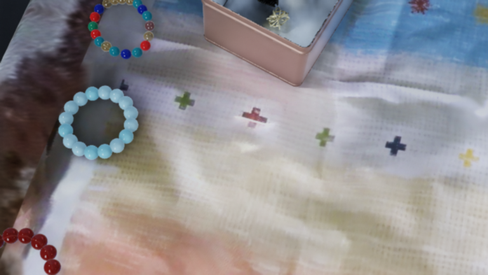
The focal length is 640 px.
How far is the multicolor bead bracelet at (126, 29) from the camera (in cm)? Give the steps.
Real size ≈ 6.0 cm
Edge pixels: (88, 29), (153, 29)
Apparent size = 153 − 88 = 65 px
Distance = focal length × real size ÷ apparent size = 640 × 6.0 ÷ 65 = 59.1 cm
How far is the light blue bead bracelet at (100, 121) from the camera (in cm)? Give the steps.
Real size ≈ 6.5 cm
Edge pixels: (61, 124), (137, 120)
Apparent size = √((137 − 61)² + (124 − 120)²) = 76 px
Distance = focal length × real size ÷ apparent size = 640 × 6.5 ÷ 76 = 54.7 cm
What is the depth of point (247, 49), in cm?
56.6
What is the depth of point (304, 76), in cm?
56.8
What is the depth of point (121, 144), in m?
0.54
